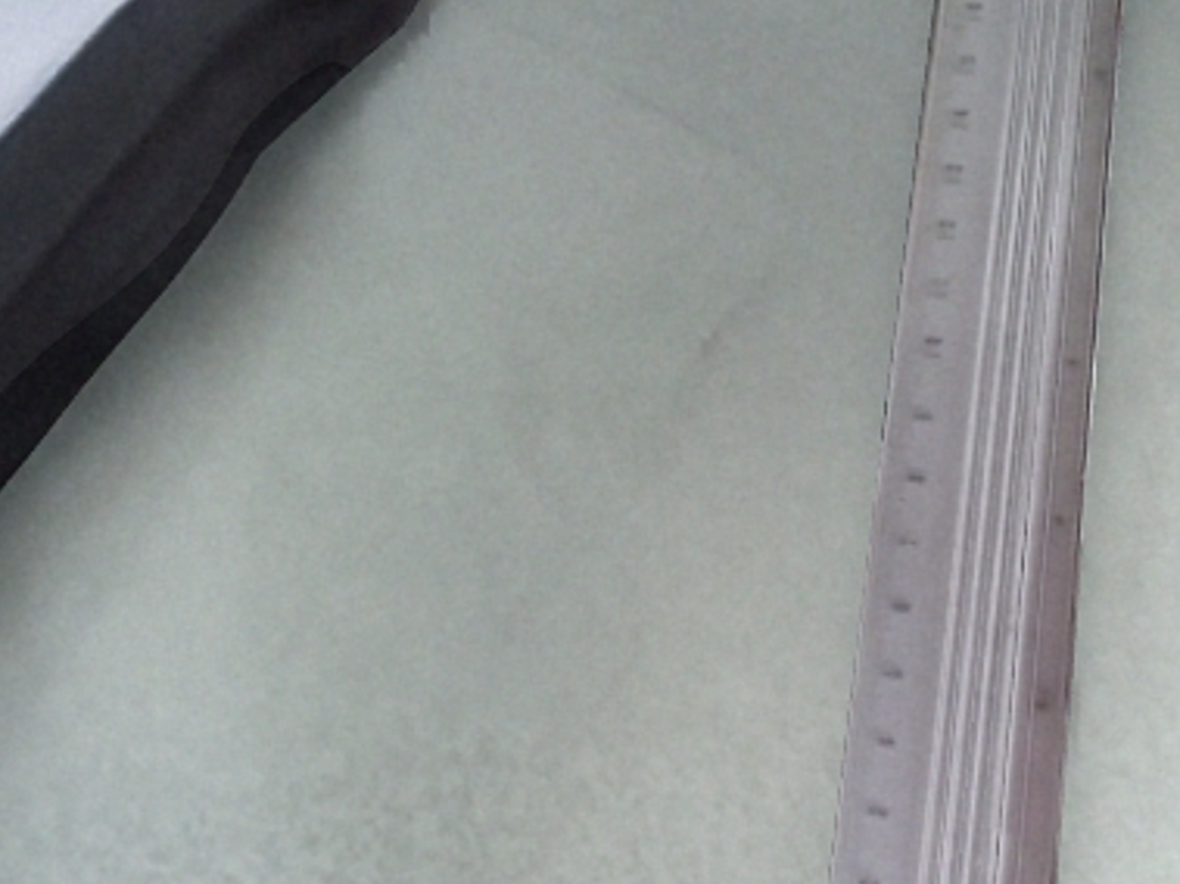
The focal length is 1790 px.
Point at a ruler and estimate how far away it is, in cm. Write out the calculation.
Pixel: (991, 630)
Edge pixels: (872, 526), (1082, 542)
Span in pixels = √((1082 - 872)² + (542 - 526)²) = 211 px
Physical span ≈ 3.0 cm
Depth = focal length × physical span / span in pixels = 1790 × 3.0 / 211 = 25.5 cm
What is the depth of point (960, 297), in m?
0.270
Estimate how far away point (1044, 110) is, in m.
0.280
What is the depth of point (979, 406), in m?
0.263
